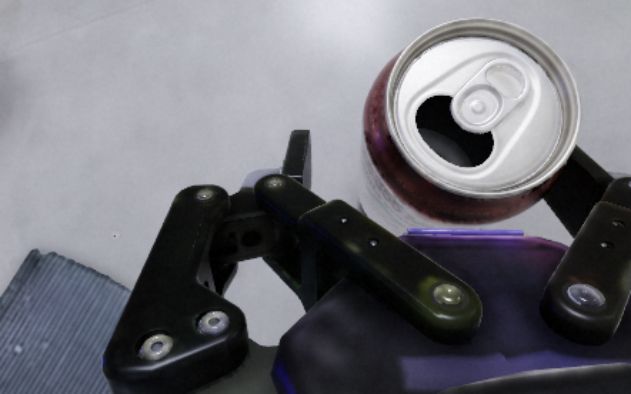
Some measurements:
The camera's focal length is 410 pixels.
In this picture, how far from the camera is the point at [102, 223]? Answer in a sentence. The image puts the point at [102, 223] at a depth of 24.6 centimeters.
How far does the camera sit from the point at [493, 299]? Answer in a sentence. From the lens, the point at [493, 299] is about 8.1 centimeters away.
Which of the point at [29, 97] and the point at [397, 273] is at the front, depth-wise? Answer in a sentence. Between the point at [29, 97] and the point at [397, 273], the lens is nearest to the point at [397, 273].
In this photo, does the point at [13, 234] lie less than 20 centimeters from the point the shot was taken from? nope
